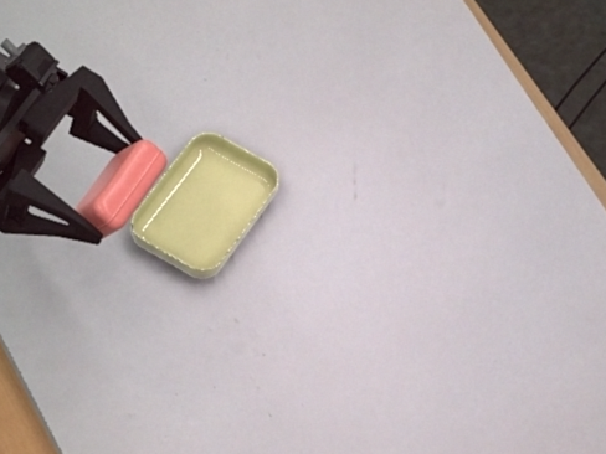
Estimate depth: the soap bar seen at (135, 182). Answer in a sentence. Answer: In this image, the depth of the soap bar seen at (135, 182) is roughly 1.63 metres.
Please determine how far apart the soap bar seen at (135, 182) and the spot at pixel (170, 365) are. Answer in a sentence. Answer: The real-world distance between the soap bar seen at (135, 182) and the spot at pixel (170, 365) is approximately 0.19 metres.
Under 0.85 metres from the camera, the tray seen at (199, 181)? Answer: No.
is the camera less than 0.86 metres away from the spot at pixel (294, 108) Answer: No.
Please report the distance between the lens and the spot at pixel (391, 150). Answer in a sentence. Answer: From the lens, the spot at pixel (391, 150) is about 1.88 metres away.
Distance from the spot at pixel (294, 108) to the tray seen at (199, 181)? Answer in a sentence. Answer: Between the tray seen at (199, 181) and the spot at pixel (294, 108), the distance is 0.11 metres.
